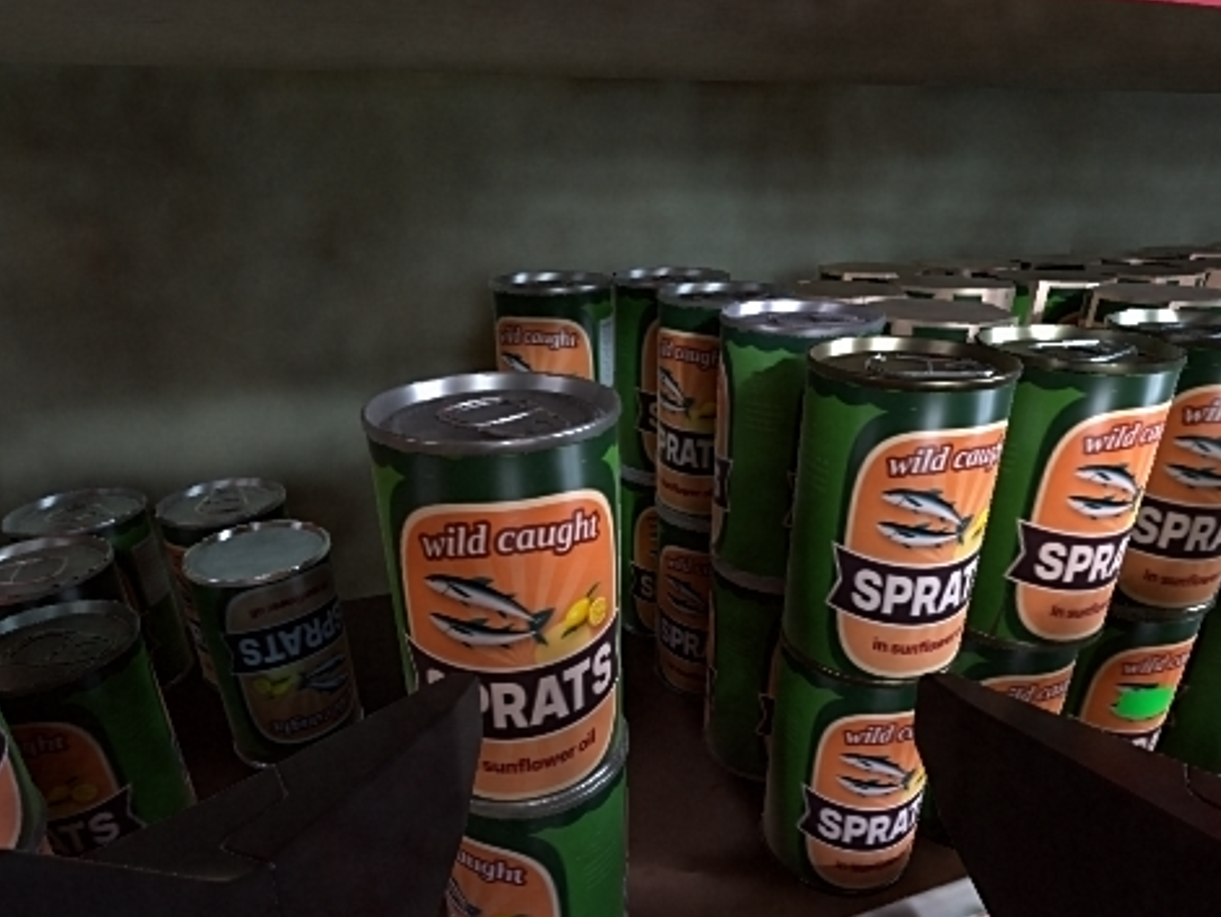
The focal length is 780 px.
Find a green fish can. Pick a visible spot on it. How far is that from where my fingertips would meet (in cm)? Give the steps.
Where the fingertips would meet: at (697, 712), depth ≈ 10.8 cm
Green fish can: at (484, 479), depth ≈ 14.1 cm
Forward = object depth - fingertip depth = 14.1 - 10.8 = 3.3 cm
Right of the fingertips ≈ -3.6 cm
Down from the fingertips ≈ -3.5 cm
Straight-line distance = √(forward² + right² + down²) = √(3.3² + (-3.6)² + (-3.5)²) = 6.0 cm
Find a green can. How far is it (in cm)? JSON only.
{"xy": [861, 461], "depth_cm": 19.3}
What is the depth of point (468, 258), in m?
0.390
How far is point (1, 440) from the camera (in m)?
0.356
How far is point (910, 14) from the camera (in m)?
0.224
